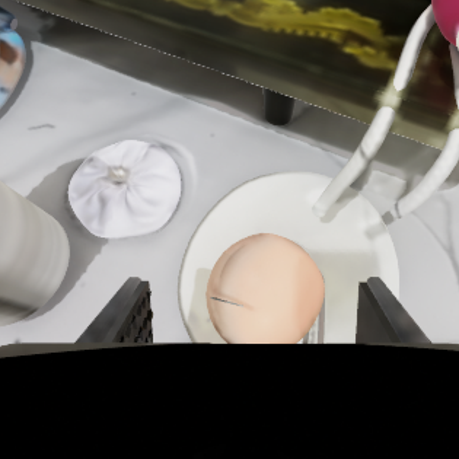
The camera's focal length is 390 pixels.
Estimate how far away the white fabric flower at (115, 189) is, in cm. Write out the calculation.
Real size: about 5.0 cm
Edges: (68, 189), (180, 189)
Size in the image = 180 - 68 = 112 px
Depth = focal length * real size / size in the image = 390 * 5.0 / 112 = 17.4 cm
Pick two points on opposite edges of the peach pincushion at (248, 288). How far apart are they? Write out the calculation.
Real size: about 4.4 cm
Edges: (207, 288), (324, 288)
Size in the image = 324 - 207 = 117 px
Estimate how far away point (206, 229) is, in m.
0.17
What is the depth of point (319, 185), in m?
0.18
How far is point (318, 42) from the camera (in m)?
0.12
